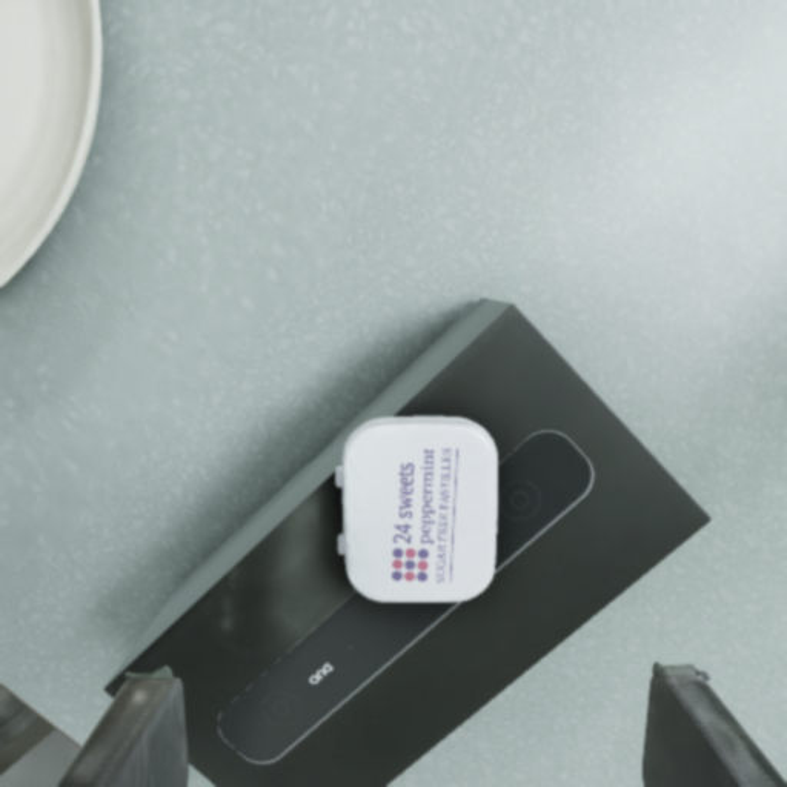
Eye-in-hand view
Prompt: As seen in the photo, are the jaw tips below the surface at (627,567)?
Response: Yes.

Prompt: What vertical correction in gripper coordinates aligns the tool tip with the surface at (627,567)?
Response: 2.5 centimetres down.

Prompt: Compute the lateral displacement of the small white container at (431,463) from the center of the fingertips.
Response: 0.8 centimetres to the right.

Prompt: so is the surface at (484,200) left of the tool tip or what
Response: No.

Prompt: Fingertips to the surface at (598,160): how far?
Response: 22.4 centimetres.

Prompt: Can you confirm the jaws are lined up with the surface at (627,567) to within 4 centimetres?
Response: No.

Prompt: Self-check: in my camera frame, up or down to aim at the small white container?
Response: Up.

